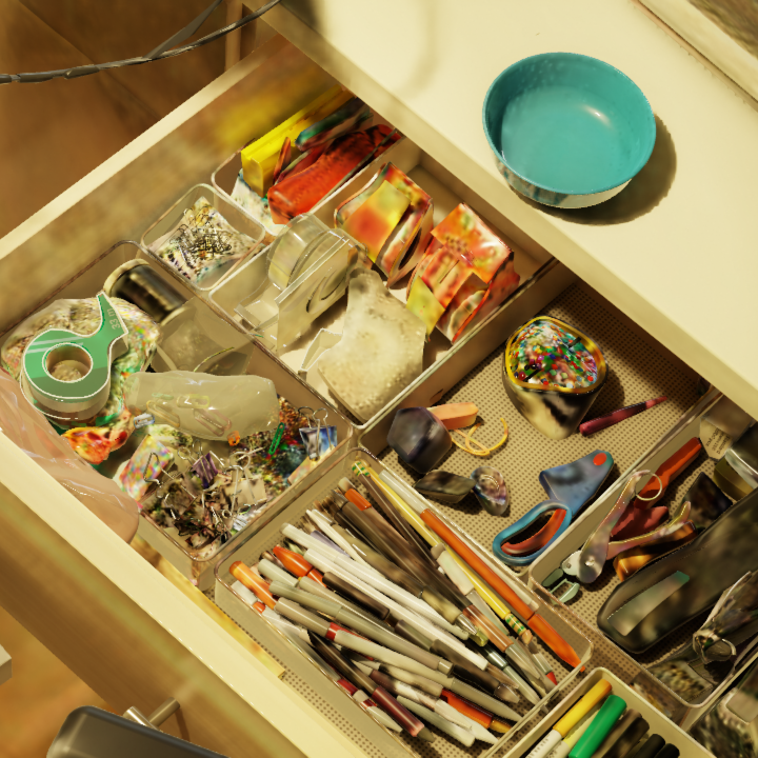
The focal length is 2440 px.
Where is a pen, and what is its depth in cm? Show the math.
Location: (479, 618)
Opposite edges: (347, 491), (539, 677)
Apparent span = √((539 - 347)² + (677 - 491)²) = 267 px
True span ≈ 19.2 cm
Depth = focal length × true span / apparent span = 2440 × 19.2 / 267 = 175.5 cm
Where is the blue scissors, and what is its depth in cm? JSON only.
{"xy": [570, 498], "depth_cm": 172.6}
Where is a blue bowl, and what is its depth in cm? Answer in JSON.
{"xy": [554, 114], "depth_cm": 167.3}
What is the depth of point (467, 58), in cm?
169.1
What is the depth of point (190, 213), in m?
1.785
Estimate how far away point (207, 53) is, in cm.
180.8
